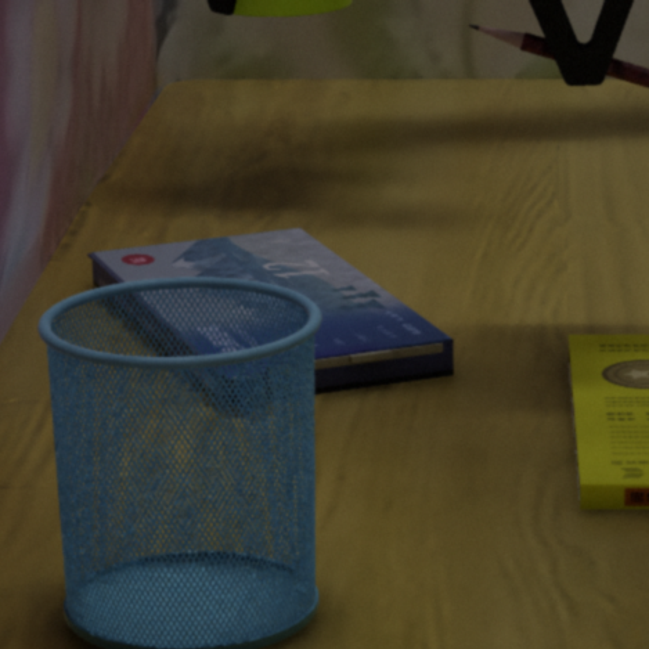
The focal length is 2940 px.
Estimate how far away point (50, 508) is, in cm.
106.1
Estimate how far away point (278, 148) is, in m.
1.565
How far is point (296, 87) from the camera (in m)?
1.703
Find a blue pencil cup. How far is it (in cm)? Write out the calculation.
Pixel: (205, 620)
Opposite edges: (56, 467), (315, 467)
Size in the image = 315 - 56 = 259 px
Physical size ≈ 8.2 cm
Distance = focal length · physical size / size in the image = 2940 · 8.2 / 259 = 93.1 cm
